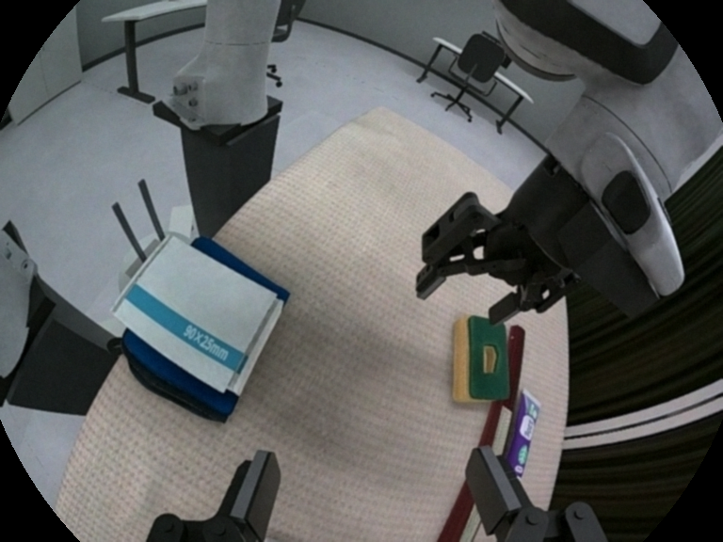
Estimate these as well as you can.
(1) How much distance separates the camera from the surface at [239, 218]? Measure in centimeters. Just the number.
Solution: 30.7
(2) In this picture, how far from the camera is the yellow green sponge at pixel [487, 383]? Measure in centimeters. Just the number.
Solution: 27.4
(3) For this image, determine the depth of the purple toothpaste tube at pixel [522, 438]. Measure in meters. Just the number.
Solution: 0.260
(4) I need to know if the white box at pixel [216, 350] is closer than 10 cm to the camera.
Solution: no
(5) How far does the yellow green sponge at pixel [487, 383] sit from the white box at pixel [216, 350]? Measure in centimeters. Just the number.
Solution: 28.4
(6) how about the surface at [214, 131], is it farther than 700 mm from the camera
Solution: no
